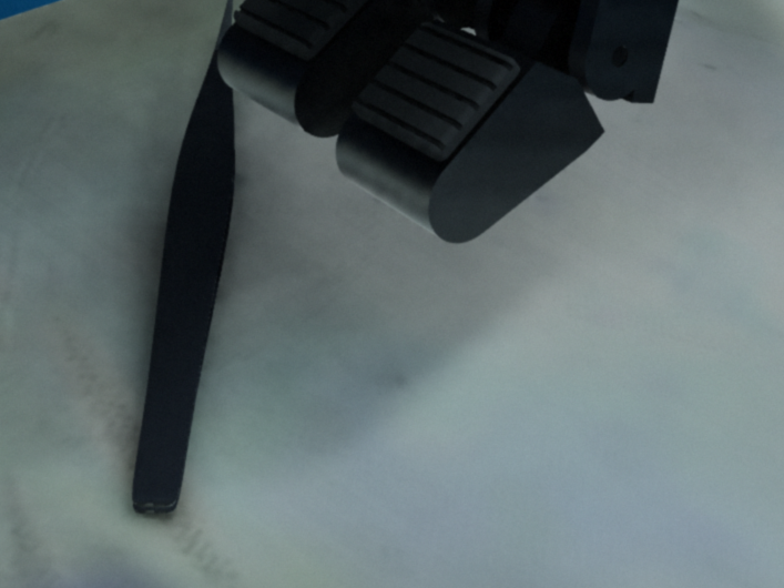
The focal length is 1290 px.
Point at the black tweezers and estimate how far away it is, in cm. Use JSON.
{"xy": [176, 341], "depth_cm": 18.8}
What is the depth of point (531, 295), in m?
0.232
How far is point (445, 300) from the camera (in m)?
0.223
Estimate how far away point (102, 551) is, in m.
0.161
